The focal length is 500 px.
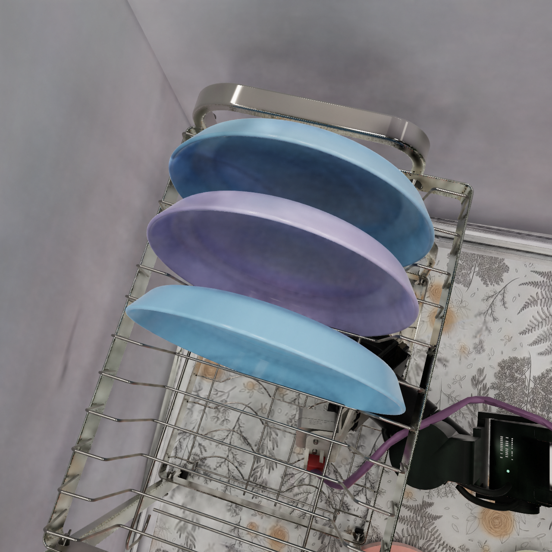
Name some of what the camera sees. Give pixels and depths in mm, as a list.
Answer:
- silver metal dish rack [221, 98]: 392 mm
- light blue plate [180, 309]: 270 mm

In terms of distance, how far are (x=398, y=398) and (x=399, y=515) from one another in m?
0.492

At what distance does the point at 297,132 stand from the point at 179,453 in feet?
1.963

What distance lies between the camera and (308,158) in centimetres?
33.5

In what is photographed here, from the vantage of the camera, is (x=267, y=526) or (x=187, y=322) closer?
(x=187, y=322)

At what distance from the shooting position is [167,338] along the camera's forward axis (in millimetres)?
405

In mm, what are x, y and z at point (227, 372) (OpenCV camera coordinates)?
(-74, 148, 763)

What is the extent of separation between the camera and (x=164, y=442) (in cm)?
76.5

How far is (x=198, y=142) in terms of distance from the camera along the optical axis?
349mm

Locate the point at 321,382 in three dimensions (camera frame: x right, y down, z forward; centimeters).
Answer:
(3.9, 9.0, 42.1)

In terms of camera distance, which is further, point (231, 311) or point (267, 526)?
point (267, 526)

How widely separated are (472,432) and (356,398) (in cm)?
40.0

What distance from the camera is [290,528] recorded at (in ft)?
2.319

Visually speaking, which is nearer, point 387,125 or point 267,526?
point 387,125

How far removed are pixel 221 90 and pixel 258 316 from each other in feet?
0.707

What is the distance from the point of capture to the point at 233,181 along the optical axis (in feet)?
1.323

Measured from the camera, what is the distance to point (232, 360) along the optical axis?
1.436 ft

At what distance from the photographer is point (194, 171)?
391 millimetres
